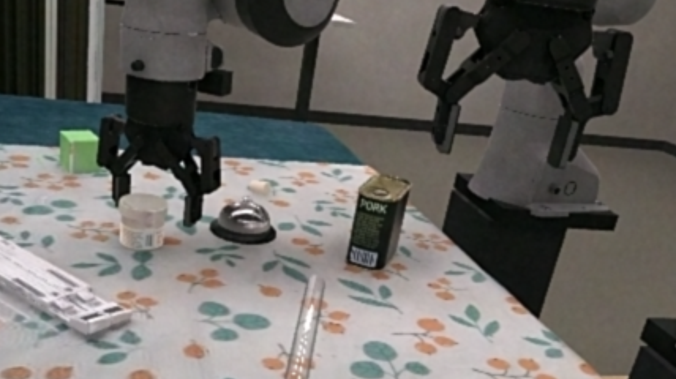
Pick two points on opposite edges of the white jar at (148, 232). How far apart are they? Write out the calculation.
True span ≈ 4.9 cm
Opposite edges: (120, 232), (164, 232)
Span in the image = 164 - 120 = 44 px
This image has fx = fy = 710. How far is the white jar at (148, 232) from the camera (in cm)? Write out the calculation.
Distance from the camera = focal length × true span / span in the image = 710 × 4.9 / 44 = 79.1 cm
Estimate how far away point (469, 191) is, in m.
1.168
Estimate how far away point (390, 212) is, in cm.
81.0
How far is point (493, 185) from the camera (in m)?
1.104
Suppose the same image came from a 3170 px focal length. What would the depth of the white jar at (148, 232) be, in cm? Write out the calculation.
Distance from the camera = focal length × true span / span in the image = 3170 × 4.9 / 44 = 353.0 cm
